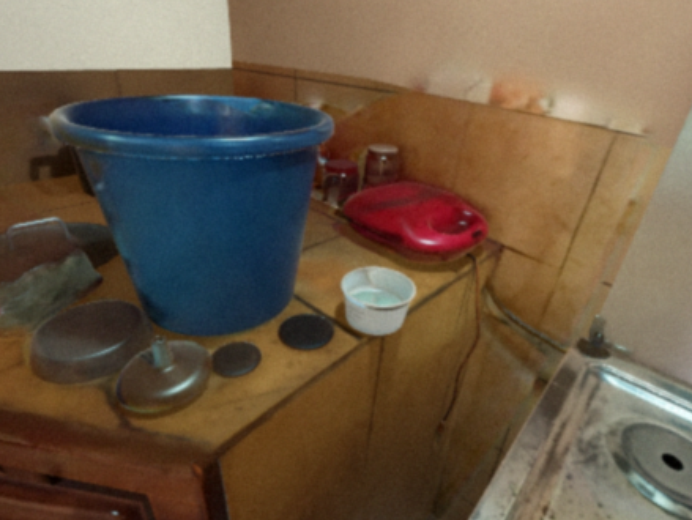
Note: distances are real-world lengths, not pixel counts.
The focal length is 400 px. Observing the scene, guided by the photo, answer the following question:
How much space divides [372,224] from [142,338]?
1.379 feet

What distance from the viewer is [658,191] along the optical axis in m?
0.551

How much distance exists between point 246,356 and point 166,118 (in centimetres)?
37.1

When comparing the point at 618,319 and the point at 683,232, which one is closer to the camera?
the point at 683,232

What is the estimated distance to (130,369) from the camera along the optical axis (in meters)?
0.435

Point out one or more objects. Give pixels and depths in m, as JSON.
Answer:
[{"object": "grey cloth", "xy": [18, 306], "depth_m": 0.541}, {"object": "blue plastic bucket", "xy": [224, 213], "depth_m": 0.418}, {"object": "white dish soap tub", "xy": [372, 308], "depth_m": 0.515}, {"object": "red electric appliance", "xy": [432, 238], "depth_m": 0.678}, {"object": "small burner cap", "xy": [234, 366], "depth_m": 0.472}]

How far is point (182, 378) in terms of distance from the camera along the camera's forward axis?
42.6 centimetres

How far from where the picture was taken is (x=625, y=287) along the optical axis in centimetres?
58.6

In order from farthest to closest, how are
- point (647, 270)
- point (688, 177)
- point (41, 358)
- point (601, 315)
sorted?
point (601, 315)
point (647, 270)
point (688, 177)
point (41, 358)

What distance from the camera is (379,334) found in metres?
0.546

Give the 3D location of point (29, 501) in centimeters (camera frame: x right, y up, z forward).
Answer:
(-31.3, -23.8, 40.0)

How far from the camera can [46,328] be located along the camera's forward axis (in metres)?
0.481

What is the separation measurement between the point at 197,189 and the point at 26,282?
38.2 cm

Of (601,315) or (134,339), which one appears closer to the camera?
(134,339)

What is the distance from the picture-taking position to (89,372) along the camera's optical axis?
1.466ft

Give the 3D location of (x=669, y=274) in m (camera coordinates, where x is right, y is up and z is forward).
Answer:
(0.456, -0.021, 0.552)

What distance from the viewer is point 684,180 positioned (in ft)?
1.745

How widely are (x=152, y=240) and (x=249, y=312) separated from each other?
151 mm
